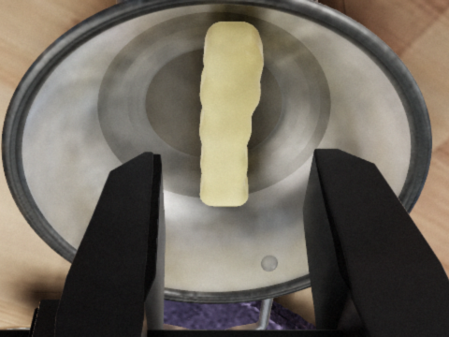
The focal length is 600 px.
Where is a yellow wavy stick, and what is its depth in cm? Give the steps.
Location: (226, 126)
Endpoints: (201, 111), (251, 116)
Apparent size = √((251 − 201)² + (116 − 111)²) = 50 px
Actual size ≈ 1.2 cm
Depth = focal length × actual size / apparent size = 600 × 1.2 / 50 = 14.4 cm
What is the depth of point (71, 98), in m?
0.15
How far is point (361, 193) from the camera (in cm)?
11.1
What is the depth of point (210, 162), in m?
0.16
